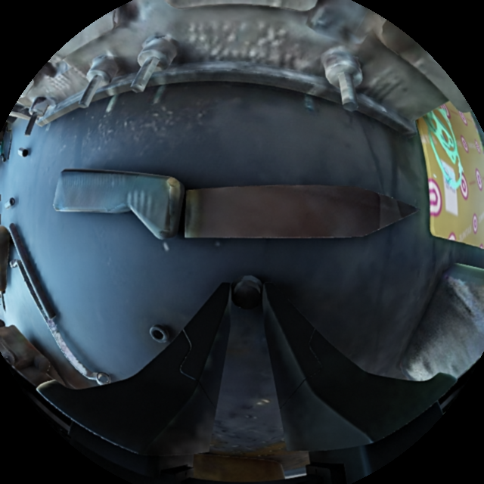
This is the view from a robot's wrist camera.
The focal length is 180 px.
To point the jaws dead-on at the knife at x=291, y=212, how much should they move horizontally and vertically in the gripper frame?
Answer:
0.9 inches right, then 1.4 inches up
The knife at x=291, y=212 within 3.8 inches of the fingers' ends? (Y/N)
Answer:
Y
